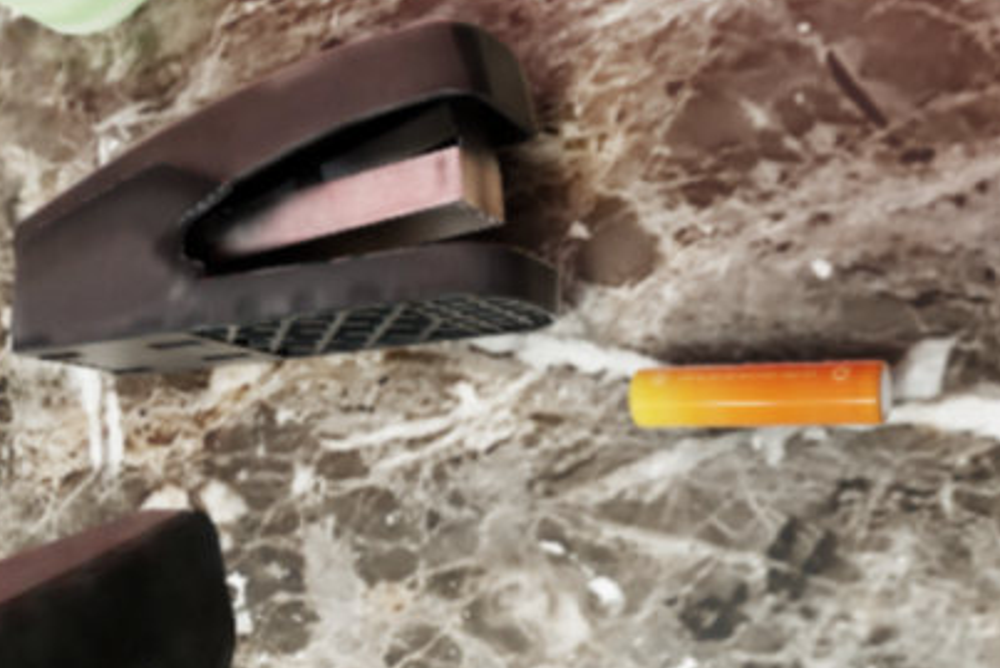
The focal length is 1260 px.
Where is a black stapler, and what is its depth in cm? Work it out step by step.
Position in the image: (202, 254)
Endpoints: (258, 80), (290, 360)
Size in pixels = √((290 − 258)² + (360 − 80)²) = 282 px
Physical size ≈ 5.3 cm
Depth = focal length × physical size ÷ size in pixels = 1260 × 5.3 ÷ 282 = 23.7 cm
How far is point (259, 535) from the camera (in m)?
0.249
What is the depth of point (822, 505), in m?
0.208
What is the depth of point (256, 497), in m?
0.250
